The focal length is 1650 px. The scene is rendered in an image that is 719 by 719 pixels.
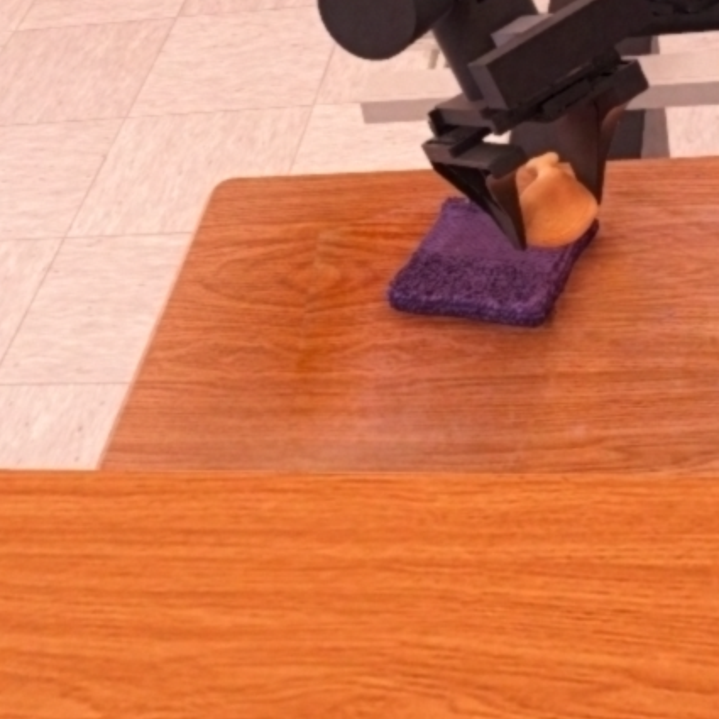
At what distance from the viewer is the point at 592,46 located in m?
0.816

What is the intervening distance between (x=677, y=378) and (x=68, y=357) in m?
1.276

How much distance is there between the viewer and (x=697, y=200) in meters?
1.075

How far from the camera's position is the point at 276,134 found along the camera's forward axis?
7.915 feet

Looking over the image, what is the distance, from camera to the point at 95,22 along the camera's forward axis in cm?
279.5

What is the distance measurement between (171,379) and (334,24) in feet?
0.963

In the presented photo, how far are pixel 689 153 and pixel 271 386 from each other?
4.269 ft

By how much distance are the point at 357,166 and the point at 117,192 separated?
358 mm

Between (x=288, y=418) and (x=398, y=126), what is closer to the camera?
(x=288, y=418)

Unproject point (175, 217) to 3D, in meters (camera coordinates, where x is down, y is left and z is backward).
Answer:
(-0.200, 0.259, -2.299)

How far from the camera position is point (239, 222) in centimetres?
115.3

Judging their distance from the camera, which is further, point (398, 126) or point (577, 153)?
point (398, 126)

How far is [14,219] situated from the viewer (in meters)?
2.374

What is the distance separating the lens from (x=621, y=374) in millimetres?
966

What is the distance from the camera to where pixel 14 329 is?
2.173 metres

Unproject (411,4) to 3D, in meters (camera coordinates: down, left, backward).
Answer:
(-0.176, -0.026, -0.806)
